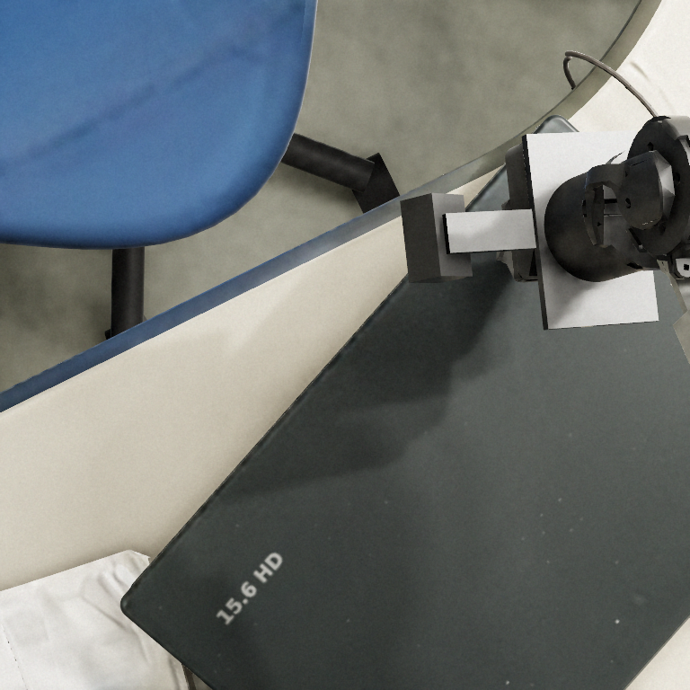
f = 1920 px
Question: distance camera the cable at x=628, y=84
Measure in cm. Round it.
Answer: About 115 cm

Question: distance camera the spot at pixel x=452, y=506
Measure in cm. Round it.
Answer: About 111 cm

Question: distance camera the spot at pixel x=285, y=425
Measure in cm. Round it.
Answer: About 110 cm

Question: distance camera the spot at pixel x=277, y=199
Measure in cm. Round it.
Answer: About 192 cm

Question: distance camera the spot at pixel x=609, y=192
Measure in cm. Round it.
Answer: About 94 cm

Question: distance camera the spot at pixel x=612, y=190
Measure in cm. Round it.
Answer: About 94 cm

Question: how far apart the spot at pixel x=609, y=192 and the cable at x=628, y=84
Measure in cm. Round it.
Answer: About 23 cm

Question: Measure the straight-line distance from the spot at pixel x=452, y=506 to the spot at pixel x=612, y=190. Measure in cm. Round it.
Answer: About 25 cm

